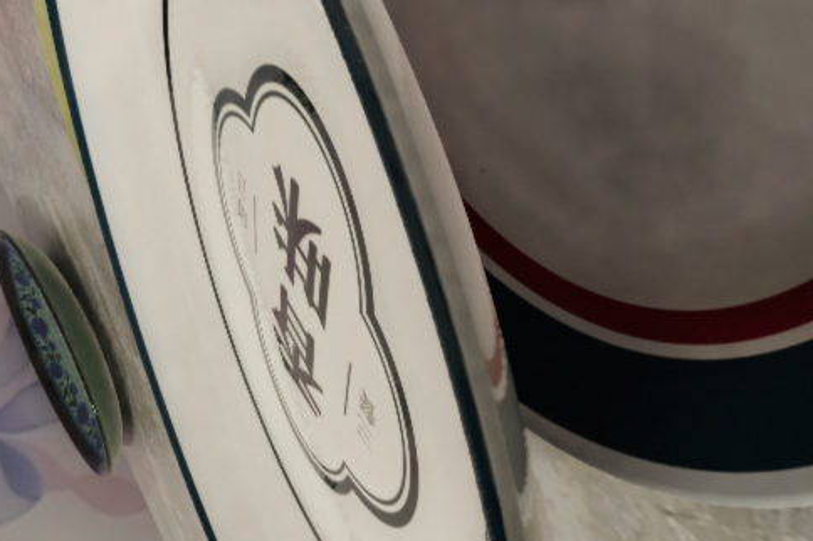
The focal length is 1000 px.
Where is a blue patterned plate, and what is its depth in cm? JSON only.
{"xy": [54, 355], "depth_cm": 62.1}
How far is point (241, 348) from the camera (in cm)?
20.3
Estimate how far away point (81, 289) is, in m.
0.53
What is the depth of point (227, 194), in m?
0.17
